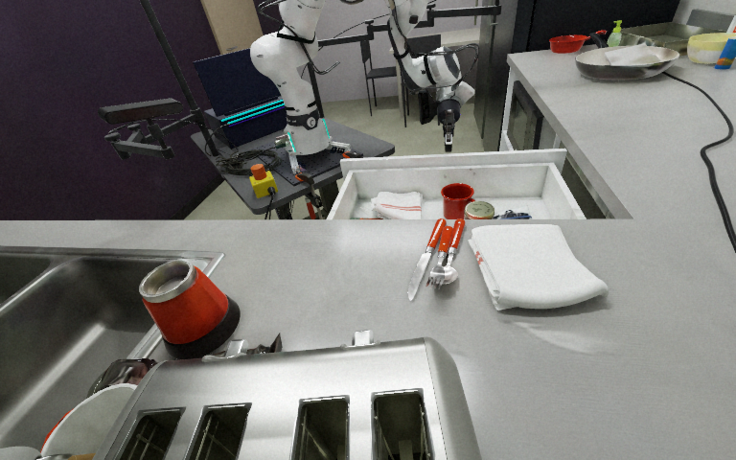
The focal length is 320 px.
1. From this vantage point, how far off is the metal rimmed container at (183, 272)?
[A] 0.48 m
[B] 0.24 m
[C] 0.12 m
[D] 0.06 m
[A] 0.48 m
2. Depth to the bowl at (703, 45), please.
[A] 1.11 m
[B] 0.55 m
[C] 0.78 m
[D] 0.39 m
[A] 1.11 m
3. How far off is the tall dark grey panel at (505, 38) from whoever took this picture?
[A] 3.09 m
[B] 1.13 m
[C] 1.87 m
[C] 1.87 m
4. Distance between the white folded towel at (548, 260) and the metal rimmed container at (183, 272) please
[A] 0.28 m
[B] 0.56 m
[B] 0.56 m
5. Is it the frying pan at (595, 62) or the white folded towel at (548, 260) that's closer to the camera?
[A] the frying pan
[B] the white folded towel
[B] the white folded towel
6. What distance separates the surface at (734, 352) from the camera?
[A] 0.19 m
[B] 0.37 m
[B] 0.37 m
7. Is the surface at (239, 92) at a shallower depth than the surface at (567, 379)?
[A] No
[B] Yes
[A] No
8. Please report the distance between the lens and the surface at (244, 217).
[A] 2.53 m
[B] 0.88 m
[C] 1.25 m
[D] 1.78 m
[A] 2.53 m
